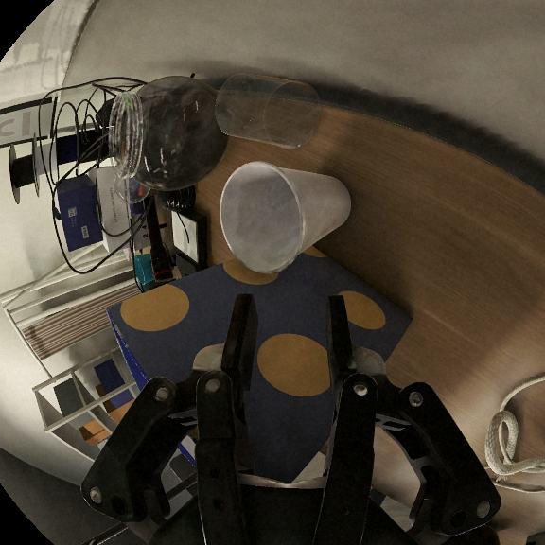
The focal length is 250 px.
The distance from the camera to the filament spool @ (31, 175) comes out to 403 millimeters.
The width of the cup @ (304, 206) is 102 millimeters.
